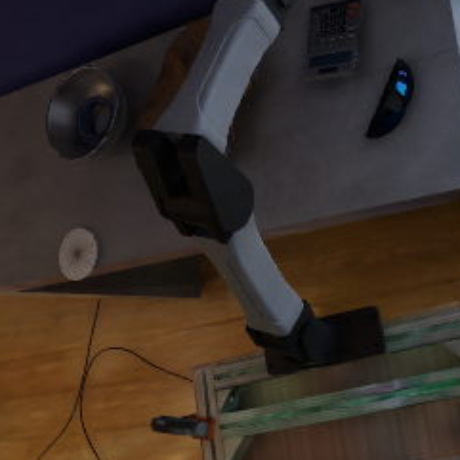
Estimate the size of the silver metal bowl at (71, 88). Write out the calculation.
Real span: about 18.9 cm
Edges: (85, 64), (85, 158)
Apparent span = 158 - 64 = 94 px
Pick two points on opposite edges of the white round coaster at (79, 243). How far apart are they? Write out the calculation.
Real span: about 10.4 cm
Edges: (78, 229), (78, 280)
Apparent span = 280 - 229 = 51 px
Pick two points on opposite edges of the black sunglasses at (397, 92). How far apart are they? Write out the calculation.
Real span: about 12.2 cm
Edges: (379, 137), (409, 67)
Apparent span = sqrt((409 - 379)^2 + (137 - 67)^2) = 76 px
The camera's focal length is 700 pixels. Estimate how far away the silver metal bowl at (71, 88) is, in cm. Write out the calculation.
Depth = focal length * real span / apparent span = 700 * 18.9 / 94 = 140.7 cm
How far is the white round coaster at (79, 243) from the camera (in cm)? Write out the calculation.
Depth = focal length * real span / apparent span = 700 * 10.4 / 51 = 142.7 cm
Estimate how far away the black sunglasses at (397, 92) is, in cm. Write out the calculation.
Depth = focal length * real span / apparent span = 700 * 12.2 / 76 = 112.4 cm
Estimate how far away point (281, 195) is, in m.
1.202
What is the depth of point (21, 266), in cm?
148.6
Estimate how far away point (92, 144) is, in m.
1.437
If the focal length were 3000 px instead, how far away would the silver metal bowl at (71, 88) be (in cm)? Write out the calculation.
Depth = focal length * real span / apparent span = 3000 * 18.9 / 94 = 603.2 cm
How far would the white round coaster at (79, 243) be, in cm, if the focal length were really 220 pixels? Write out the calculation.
Depth = focal length * real span / apparent span = 220 * 10.4 / 51 = 44.9 cm
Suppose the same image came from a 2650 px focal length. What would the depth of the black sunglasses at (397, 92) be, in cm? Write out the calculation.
Depth = focal length * real span / apparent span = 2650 * 12.2 / 76 = 425.4 cm
